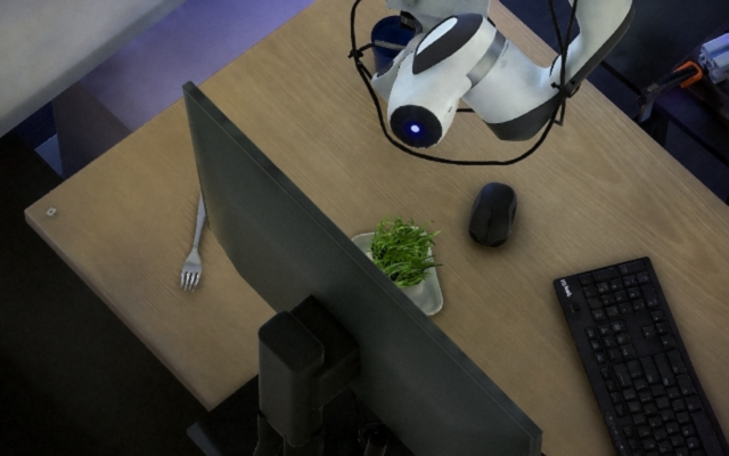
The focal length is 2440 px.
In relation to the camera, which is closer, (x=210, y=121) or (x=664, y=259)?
(x=210, y=121)

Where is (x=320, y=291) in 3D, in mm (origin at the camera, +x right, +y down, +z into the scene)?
(-52, 75, 2897)

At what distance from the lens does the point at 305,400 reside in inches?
115.31

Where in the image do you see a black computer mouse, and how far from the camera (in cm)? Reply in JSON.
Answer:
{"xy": [488, 217], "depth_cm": 337.4}

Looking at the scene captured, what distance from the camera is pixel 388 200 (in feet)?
11.224

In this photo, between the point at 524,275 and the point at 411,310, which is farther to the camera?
the point at 524,275

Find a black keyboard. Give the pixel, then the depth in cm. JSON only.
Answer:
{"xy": [629, 381], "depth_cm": 326.5}

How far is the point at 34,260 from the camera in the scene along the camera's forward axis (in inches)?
148.37

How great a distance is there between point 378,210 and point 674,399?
49.3 cm

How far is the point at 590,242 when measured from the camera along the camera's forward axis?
133.69 inches

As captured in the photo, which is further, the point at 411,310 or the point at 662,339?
the point at 662,339

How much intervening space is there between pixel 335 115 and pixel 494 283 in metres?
0.348

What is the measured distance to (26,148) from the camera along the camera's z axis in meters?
3.869

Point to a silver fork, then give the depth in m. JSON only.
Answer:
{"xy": [195, 267], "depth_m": 3.358}

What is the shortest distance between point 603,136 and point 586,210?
0.414 feet

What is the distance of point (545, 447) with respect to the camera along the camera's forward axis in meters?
3.238

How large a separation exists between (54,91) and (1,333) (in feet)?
1.245

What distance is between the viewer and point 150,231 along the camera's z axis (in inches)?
133.29

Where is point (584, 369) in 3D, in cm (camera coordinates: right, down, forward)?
(29.6, 19.0, 328.0)

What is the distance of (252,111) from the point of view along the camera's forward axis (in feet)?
11.445
